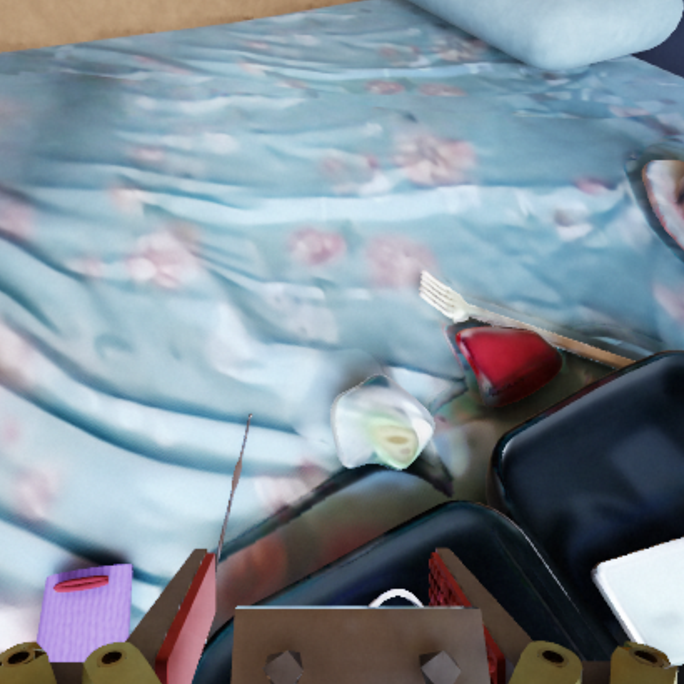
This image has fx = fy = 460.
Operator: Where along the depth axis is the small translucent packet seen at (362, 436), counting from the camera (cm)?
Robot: That's 36.8 cm.
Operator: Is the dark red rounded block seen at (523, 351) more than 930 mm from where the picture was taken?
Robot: no
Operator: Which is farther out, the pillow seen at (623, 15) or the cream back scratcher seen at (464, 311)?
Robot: The pillow is further away.
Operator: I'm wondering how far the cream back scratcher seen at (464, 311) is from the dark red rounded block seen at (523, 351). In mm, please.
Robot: It's about 73 mm.
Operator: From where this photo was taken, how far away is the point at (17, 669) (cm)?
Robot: Around 8.6 cm.
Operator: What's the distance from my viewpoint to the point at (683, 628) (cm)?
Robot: That's 29.2 cm.
